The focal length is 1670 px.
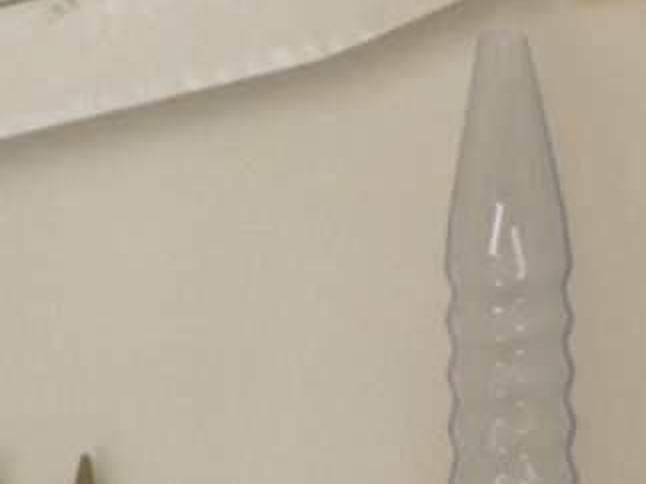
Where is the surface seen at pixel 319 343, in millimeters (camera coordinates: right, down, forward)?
(0, 8, 131)

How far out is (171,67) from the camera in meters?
0.128

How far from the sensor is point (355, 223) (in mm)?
132

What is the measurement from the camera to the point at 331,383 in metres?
0.130

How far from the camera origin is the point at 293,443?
0.424 ft

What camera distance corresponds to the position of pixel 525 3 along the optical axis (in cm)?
13.4

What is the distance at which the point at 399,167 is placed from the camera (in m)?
0.132

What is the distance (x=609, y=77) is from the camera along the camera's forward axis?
0.132 metres

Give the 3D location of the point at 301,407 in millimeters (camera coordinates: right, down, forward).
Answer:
(-2, 13, 130)

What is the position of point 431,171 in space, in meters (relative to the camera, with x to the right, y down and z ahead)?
(0.009, -0.006, 0.132)

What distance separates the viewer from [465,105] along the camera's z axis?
0.133 metres

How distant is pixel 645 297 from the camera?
0.128 meters

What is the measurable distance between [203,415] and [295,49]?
29 millimetres
